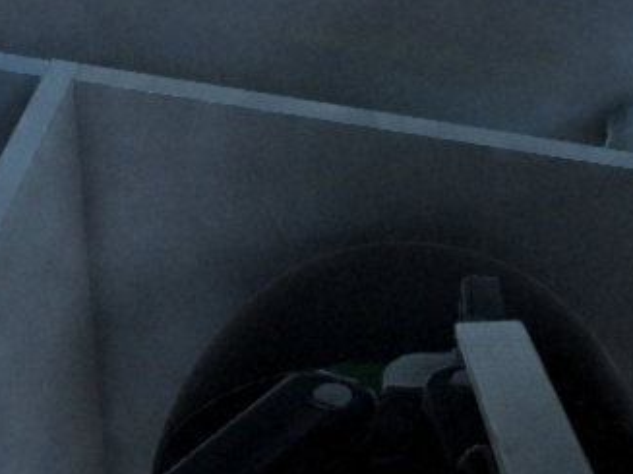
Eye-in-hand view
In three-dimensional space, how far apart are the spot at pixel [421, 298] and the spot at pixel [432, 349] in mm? Just about 21 millimetres.
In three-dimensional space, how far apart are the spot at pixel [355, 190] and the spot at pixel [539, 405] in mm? Just about 218 millimetres.
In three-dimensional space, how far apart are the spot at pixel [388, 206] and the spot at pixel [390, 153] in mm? Just about 24 millimetres.
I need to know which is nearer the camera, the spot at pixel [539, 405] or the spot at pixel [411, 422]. The spot at pixel [539, 405], I think.
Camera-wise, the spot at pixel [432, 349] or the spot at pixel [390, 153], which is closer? Pretty sure it's the spot at pixel [432, 349].
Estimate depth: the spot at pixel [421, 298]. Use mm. Depth: 278 millimetres.
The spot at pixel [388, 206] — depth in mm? It's 321 millimetres away.
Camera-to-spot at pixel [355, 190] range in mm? That's 318 millimetres.
